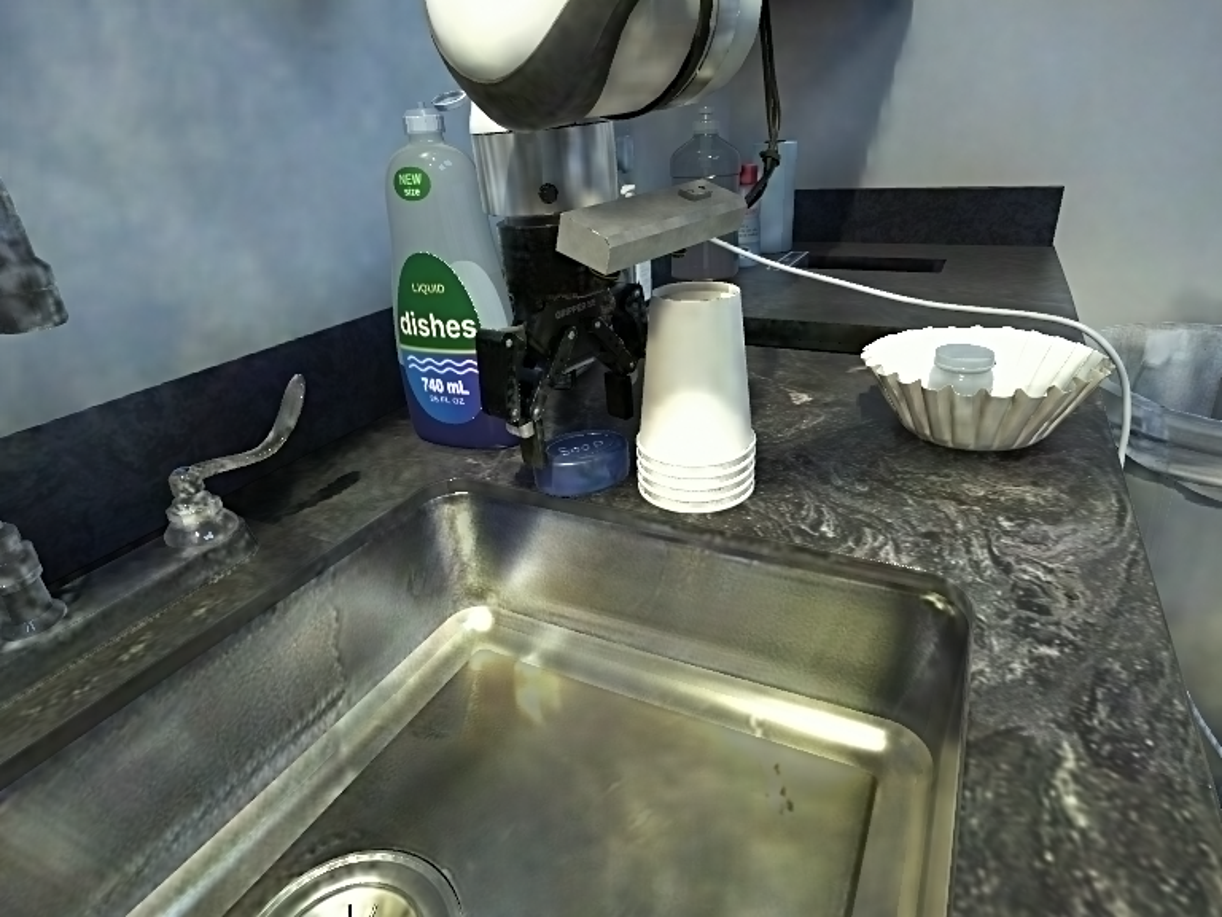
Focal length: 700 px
Determine the length of the white stacked cups at pixel x=699, y=343. Reply in plain English.
It's about 12.9 centimetres long.

How wide is the white stacked cups at pixel x=699, y=343 where the fingers would close on it? Reply in plain English.
6.9 centimetres or so.

From where this photo was taken, how far away is the white stacked cups at pixel x=699, y=343? Reply in plain English.
I'd estimate 44.5 centimetres.

